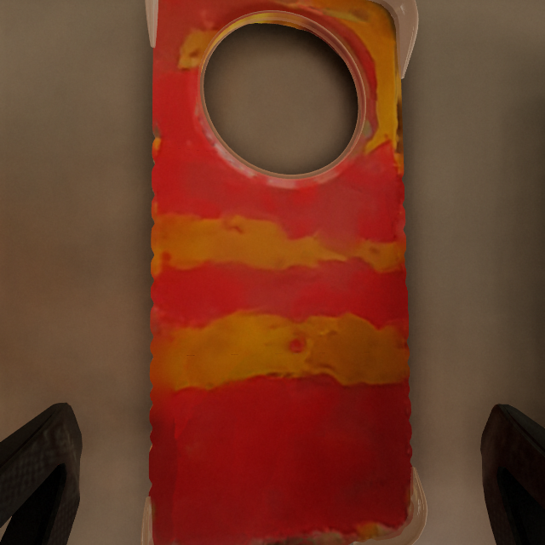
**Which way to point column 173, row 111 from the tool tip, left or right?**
The side of the gripper that point column 173, row 111 is on is the left.

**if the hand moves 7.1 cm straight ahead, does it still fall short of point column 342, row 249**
No

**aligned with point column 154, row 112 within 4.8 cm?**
No

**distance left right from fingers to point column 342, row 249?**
The side-to-side move that centers the gripper on point column 342, row 249 is 2 cm to the right.

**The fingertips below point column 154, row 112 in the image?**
Yes.

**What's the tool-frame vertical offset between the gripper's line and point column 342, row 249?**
In the end effector's frame, point column 342, row 249's up/down displacement from the approach line is 2 cm up.

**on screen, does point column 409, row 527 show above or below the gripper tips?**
Point column 409, row 527 appears below the gripper tips in the photo.

